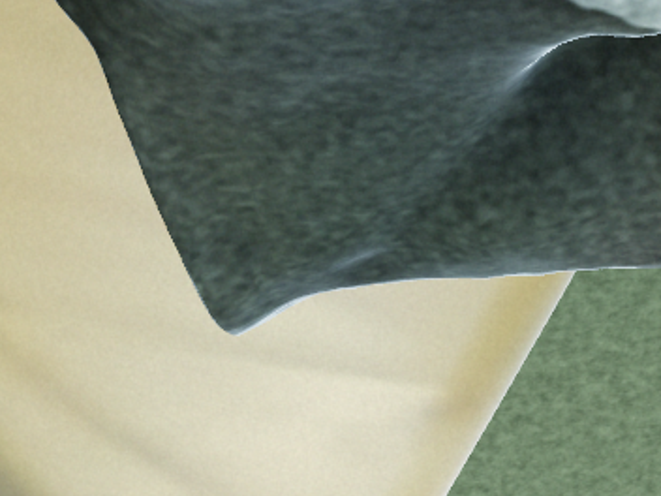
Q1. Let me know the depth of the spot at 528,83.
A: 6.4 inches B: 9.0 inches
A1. A

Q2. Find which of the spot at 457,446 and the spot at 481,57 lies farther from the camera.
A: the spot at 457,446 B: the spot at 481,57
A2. A

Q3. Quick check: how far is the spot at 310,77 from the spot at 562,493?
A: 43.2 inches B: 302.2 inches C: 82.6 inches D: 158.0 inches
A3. A

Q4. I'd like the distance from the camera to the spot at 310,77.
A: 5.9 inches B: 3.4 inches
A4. A

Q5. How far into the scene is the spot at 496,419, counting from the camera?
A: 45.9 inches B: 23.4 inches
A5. A

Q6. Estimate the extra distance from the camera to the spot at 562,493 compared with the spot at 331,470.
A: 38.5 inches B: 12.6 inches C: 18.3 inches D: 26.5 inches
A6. D

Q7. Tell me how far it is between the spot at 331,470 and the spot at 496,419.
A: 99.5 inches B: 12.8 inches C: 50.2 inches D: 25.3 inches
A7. D

